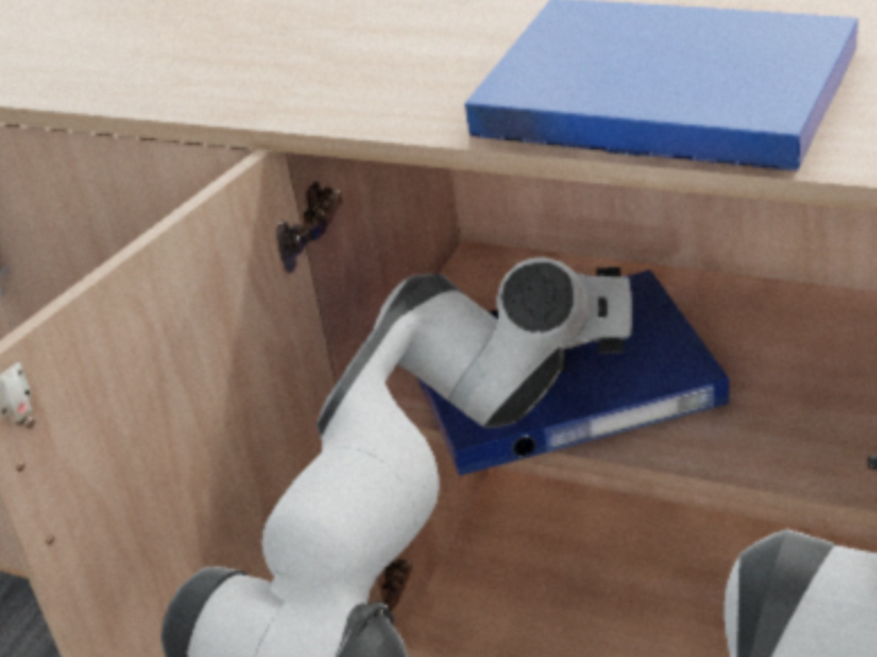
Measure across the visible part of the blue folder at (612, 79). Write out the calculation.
True size ~ 32.1 cm
Endpoints: (492, 71), (835, 94)
Apparent size = sqrt((835 - 492)**2 + (94 - 71)**2) = 344 px
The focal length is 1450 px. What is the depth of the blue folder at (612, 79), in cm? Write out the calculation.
Distance from the camera = focal length * true size / apparent size = 1450 * 32.1 / 344 = 135.3 cm
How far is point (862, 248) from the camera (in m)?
1.741
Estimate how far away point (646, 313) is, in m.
1.742
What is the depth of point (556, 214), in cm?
191.0
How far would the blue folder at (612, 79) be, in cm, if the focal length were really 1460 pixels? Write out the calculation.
Distance from the camera = focal length * true size / apparent size = 1460 * 32.1 / 344 = 136.2 cm
